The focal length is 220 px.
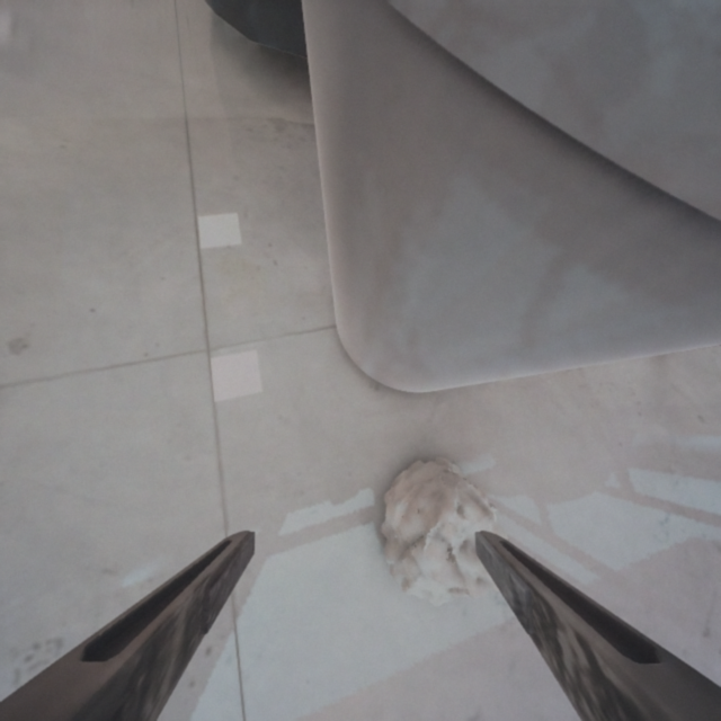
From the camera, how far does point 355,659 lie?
18.9 cm

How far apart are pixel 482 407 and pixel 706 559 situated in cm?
28.4

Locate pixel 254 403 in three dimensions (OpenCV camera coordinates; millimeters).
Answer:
(-110, 45, 231)

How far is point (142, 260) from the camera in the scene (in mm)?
257

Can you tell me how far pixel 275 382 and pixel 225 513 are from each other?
125 mm

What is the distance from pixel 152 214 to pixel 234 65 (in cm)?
30.5

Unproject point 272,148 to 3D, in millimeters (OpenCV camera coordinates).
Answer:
(-126, -303, 321)

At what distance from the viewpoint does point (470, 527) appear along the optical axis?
0.14 m

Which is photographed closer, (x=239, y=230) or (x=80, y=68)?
(x=239, y=230)

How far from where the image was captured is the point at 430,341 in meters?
0.10

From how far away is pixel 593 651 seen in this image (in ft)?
0.16

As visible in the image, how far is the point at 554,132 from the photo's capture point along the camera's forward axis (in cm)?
3.1

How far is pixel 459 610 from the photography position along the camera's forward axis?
20.6 cm

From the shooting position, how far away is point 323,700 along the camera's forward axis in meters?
0.18

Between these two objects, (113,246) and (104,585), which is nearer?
(104,585)

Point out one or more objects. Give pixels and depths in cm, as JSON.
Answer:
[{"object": "white crumpled trash", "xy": [423, 528], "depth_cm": 15.0}]

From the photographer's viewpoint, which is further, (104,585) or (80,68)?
(80,68)

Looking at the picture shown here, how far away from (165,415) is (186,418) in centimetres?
2.0
